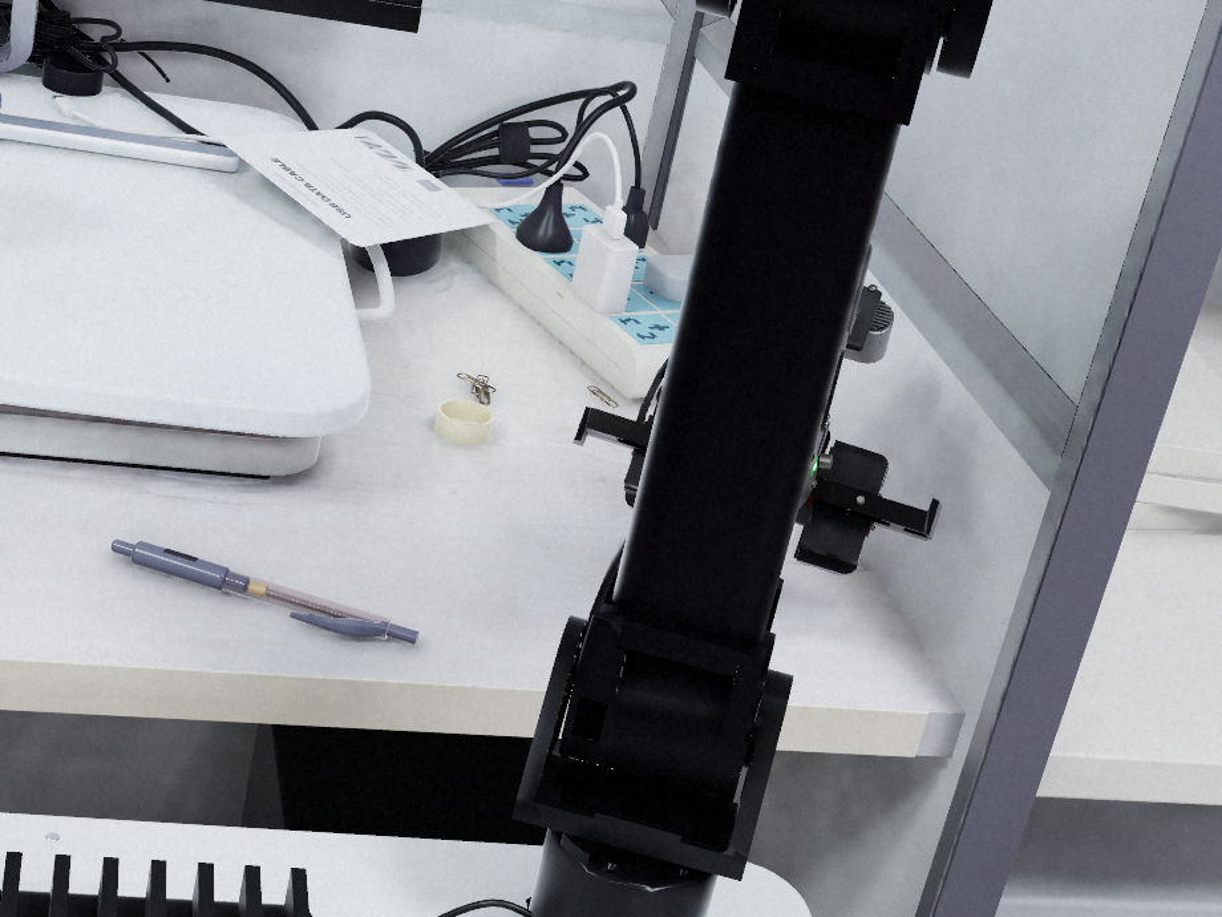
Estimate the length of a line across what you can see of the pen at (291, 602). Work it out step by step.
Real span ≈ 14.4 cm
Edges: (111, 546), (417, 642)
Apparent span = √((417 − 111)² + (642 − 546)²) = 321 px
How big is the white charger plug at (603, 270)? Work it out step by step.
Real span ≈ 4.4 cm
Edges: (595, 312), (610, 238)
Apparent span = √((610 − 595)² + (312 − 238)²) = 76 px
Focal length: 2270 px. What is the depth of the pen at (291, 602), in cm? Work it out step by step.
Distance = focal length × real span ÷ apparent span = 2270 × 14.4 ÷ 321 = 101.8 cm
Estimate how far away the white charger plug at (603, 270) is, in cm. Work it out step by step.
Distance = focal length × real span ÷ apparent span = 2270 × 4.4 ÷ 76 = 131.4 cm
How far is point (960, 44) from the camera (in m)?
0.660
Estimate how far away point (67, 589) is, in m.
0.987
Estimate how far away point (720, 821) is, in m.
0.784
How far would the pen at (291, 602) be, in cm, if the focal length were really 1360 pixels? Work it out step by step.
Distance = focal length × real span ÷ apparent span = 1360 × 14.4 ÷ 321 = 61.0 cm
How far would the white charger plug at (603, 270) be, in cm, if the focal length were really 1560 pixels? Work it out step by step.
Distance = focal length × real span ÷ apparent span = 1560 × 4.4 ÷ 76 = 90.3 cm
